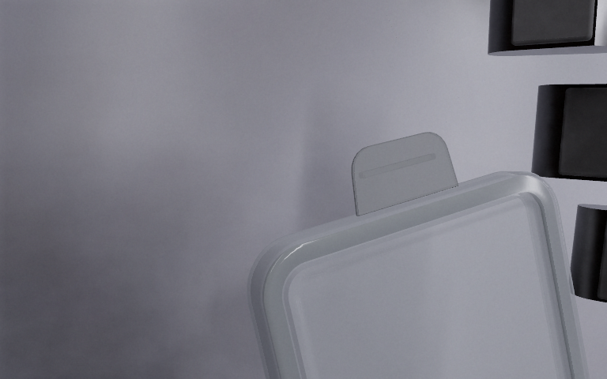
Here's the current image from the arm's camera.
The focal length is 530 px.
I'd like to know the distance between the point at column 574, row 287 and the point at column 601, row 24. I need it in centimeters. 8.1
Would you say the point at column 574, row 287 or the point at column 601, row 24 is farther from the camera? point at column 574, row 287
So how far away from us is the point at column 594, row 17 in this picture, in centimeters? 13.8
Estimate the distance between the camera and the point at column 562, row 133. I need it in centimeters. 16.1
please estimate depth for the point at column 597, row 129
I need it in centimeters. 15.6
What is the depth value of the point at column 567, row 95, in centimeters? 15.9
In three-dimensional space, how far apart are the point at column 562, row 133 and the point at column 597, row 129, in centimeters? 0.9
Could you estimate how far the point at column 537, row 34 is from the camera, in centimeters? 14.4
